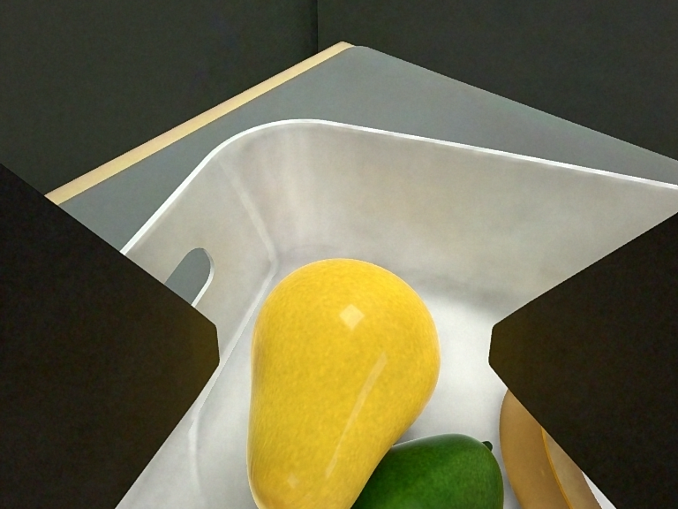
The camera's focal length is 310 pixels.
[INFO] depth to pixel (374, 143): 13.6 cm.
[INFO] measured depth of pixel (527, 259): 15.4 cm.
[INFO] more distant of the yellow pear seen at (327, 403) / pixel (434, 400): Pixel (434, 400).
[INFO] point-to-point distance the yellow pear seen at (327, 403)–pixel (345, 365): 1.1 cm.
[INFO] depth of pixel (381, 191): 15.3 cm.
